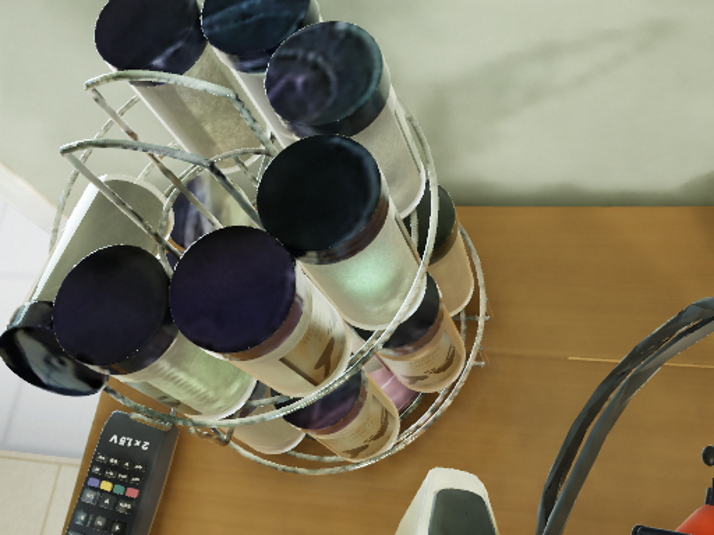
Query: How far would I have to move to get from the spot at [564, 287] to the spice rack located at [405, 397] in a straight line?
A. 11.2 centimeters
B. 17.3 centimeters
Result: A.
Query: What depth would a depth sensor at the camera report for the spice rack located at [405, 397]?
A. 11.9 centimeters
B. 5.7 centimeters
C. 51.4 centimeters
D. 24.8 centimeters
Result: C.
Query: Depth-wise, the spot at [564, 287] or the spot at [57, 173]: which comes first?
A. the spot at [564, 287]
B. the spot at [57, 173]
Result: A.
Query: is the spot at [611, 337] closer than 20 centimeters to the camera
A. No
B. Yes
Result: A.
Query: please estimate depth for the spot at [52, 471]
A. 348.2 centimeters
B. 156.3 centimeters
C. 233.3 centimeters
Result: B.
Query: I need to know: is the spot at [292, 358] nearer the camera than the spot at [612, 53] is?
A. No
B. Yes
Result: B.
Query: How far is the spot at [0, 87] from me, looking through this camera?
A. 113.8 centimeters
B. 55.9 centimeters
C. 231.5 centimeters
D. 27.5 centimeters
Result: B.
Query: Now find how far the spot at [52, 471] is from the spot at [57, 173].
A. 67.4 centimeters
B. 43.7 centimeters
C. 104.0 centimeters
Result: C.
